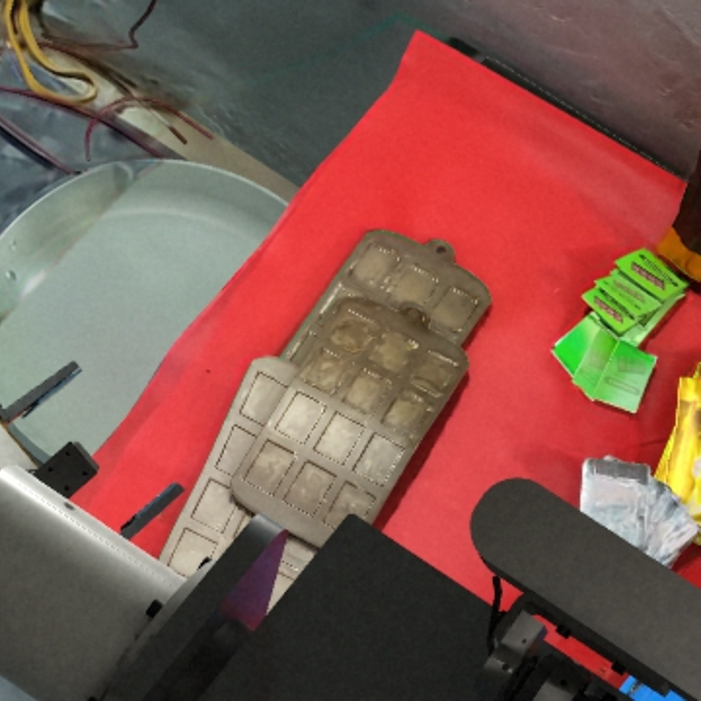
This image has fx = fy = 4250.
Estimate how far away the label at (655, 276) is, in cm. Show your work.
Real size ≈ 4.4 cm
Edges: (629, 255), (675, 293)
Size in the image = √((675 − 629)² + (293 − 255)²) = 60 px
Depth = focal length × real size / size in the image = 4250 × 4.4 / 60 = 311.7 cm
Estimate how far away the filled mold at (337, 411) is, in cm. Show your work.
Real size ≈ 10.2 cm
Edges: (290, 382), (410, 456)
Size in the image = √((410 − 290)² + (456 − 382)²) = 141 px
Depth = focal length × real size / size in the image = 4250 × 10.2 / 141 = 307.4 cm
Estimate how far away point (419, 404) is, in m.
3.060
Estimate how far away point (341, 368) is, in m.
3.068
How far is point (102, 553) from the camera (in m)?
2.127
